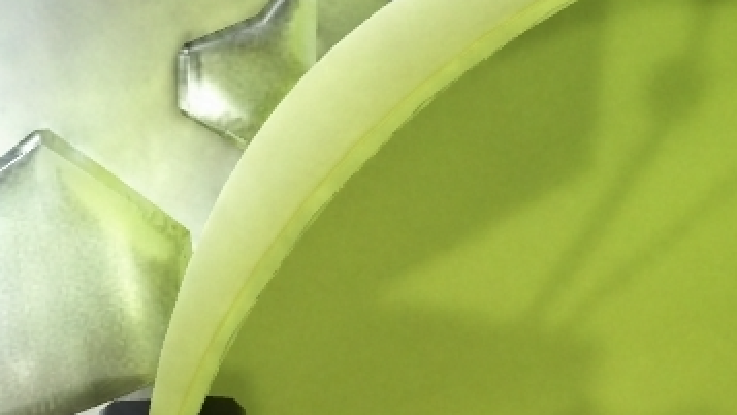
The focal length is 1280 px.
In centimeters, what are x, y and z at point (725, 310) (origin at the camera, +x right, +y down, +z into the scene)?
(4.4, 1.3, 16.8)

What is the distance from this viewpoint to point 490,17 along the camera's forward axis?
0.315 feet

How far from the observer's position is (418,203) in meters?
0.148

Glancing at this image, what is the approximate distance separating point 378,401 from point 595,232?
0.033m

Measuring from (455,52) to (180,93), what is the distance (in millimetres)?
60

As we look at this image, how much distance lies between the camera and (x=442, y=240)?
15.1cm

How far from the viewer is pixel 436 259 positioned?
15.2 cm

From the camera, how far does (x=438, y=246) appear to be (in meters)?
0.151

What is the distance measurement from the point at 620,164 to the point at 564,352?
25mm

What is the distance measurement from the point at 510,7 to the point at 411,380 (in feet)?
0.235

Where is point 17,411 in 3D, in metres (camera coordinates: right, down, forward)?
(-0.042, 0.025, 0.151)

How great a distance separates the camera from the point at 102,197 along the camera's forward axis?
147 mm

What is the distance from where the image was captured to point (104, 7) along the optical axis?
14.1 centimetres

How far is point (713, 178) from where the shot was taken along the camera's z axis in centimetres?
15.9

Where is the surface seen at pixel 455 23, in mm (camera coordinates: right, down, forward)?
(7, -14, 99)

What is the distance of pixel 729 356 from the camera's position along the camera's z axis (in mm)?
171

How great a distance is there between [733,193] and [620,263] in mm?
16
